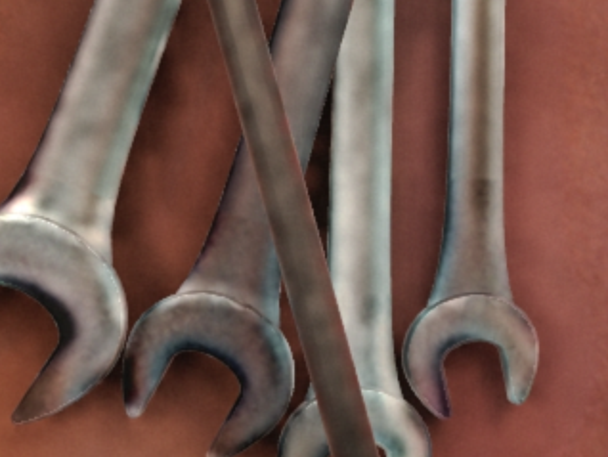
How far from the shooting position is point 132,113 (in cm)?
21.1

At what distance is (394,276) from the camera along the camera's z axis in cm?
21.8

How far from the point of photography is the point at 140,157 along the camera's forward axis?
217 mm

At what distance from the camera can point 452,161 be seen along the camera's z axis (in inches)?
8.48

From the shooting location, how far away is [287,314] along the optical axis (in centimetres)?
21.7

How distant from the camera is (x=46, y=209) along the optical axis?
210 mm

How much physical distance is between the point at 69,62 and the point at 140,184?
21mm

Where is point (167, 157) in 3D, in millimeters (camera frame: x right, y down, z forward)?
(-20, -10, 217)

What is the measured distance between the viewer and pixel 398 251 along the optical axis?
0.218 meters

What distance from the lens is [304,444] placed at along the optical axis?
211mm

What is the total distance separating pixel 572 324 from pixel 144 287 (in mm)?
64

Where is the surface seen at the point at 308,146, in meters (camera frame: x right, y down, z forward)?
(0.001, -0.012, 0.211)

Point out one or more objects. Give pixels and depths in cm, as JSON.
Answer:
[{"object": "dark combination wrench", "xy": [243, 339], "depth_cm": 21.0}, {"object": "dark offset ring wrench", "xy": [278, 182], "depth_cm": 19.6}, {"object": "large combination wrench", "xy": [79, 280], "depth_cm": 20.9}]

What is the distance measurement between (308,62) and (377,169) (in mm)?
18

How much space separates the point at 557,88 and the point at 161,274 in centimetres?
6.5
